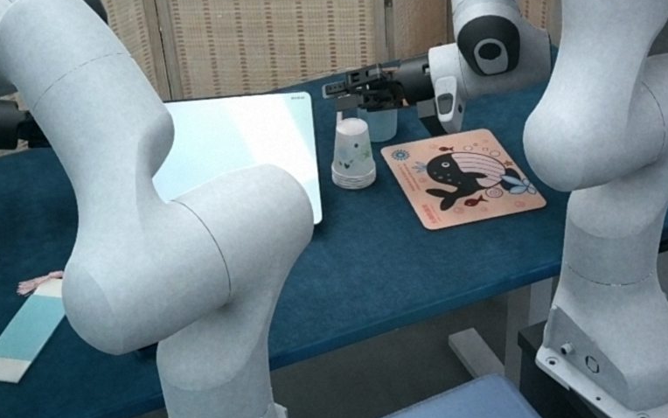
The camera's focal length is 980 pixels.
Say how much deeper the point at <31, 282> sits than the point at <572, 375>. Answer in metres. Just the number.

0.24

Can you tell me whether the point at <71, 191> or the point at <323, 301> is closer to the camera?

point at <323, 301>

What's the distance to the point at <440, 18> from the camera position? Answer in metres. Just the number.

2.43

